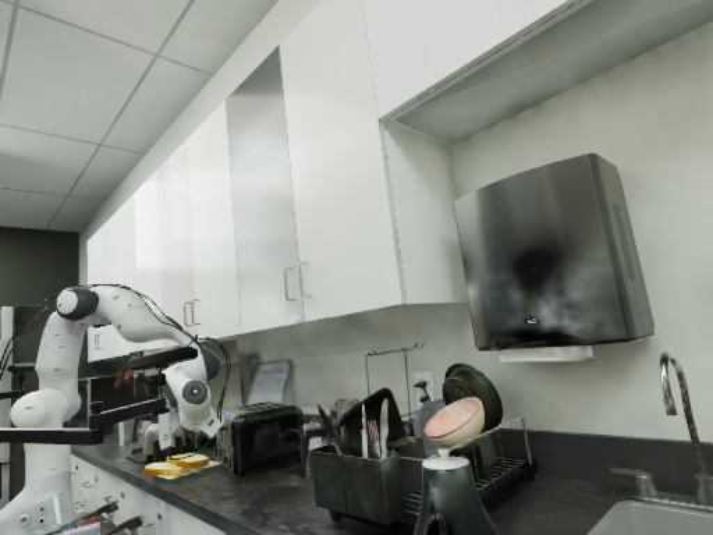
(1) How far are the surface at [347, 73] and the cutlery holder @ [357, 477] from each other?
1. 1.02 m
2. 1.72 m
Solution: 1. 1.02 m
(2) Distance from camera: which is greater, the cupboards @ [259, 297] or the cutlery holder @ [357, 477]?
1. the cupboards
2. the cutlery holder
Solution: 1. the cupboards
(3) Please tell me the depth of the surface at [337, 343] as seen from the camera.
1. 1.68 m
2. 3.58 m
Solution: 1. 1.68 m
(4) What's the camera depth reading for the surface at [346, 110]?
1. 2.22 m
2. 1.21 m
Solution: 2. 1.21 m
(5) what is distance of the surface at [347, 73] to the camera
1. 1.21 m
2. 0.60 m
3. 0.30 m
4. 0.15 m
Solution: 1. 1.21 m
